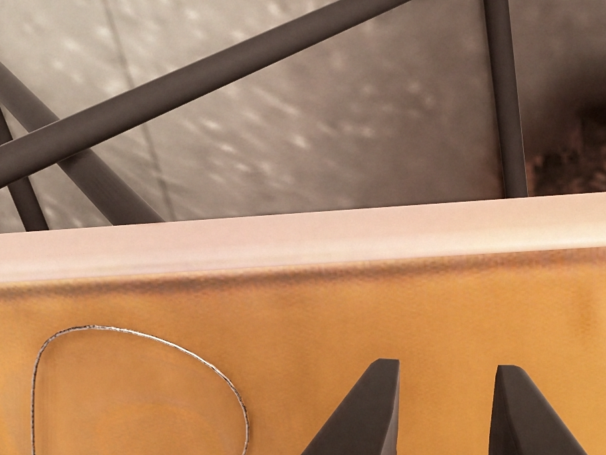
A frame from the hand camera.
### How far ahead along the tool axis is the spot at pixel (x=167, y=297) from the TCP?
44mm

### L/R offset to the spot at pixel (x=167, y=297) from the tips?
left 49mm

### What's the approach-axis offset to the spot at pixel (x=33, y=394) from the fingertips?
42mm

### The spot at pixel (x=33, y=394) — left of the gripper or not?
yes

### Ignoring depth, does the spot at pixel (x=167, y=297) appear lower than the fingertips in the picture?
no

